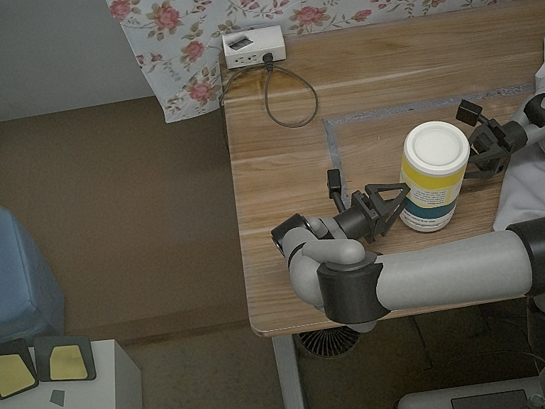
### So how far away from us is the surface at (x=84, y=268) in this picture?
Around 2.27 meters.

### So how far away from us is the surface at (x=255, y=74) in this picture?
Around 1.52 meters.

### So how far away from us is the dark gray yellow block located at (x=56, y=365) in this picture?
Around 1.76 meters.

